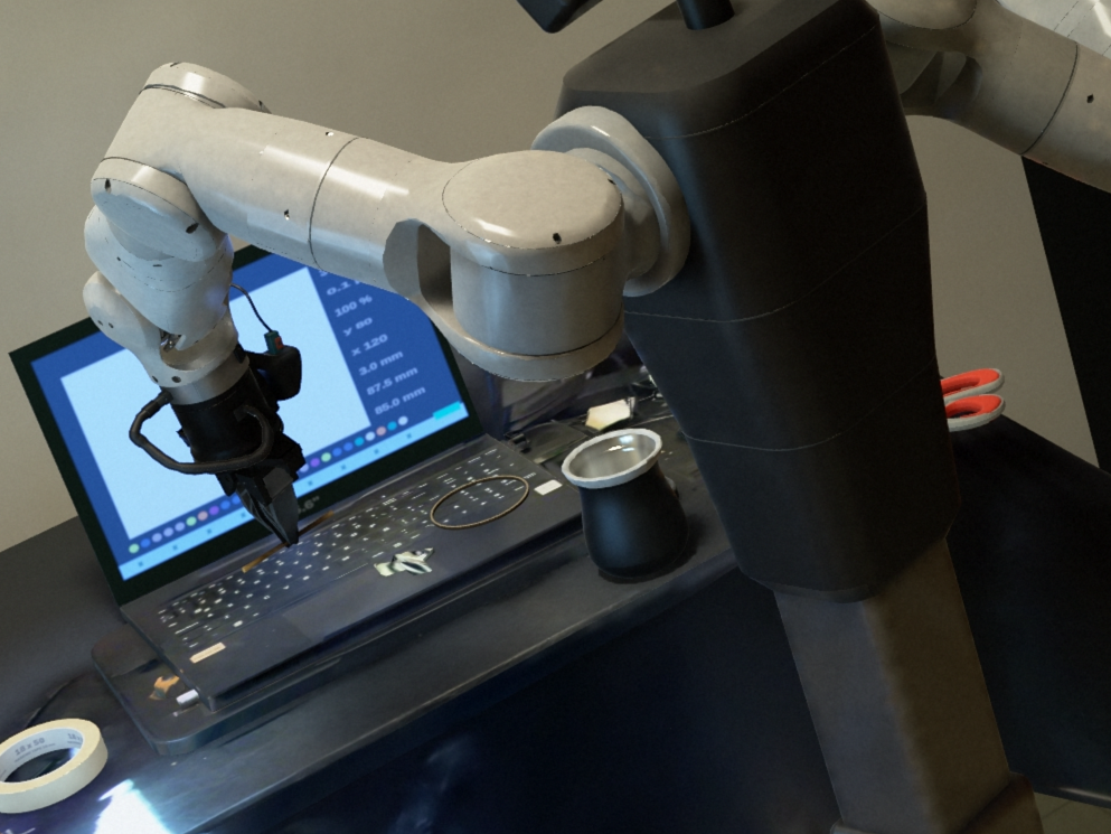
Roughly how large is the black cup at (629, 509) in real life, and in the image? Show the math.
Real size ≈ 12.2 cm
Edge pixels: (605, 434), (650, 574)
Apparent size = √((650 − 605)² + (574 − 434)²) = 147 px
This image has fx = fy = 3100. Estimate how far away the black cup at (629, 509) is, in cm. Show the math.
Distance = focal length × real size ÷ apparent size = 3100 × 12.2 ÷ 147 = 257.3 cm
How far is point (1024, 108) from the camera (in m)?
2.249
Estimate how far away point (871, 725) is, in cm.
226.5
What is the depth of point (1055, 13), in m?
2.407
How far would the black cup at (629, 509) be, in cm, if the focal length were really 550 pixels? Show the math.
Distance = focal length × real size ÷ apparent size = 550 × 12.2 ÷ 147 = 45.6 cm
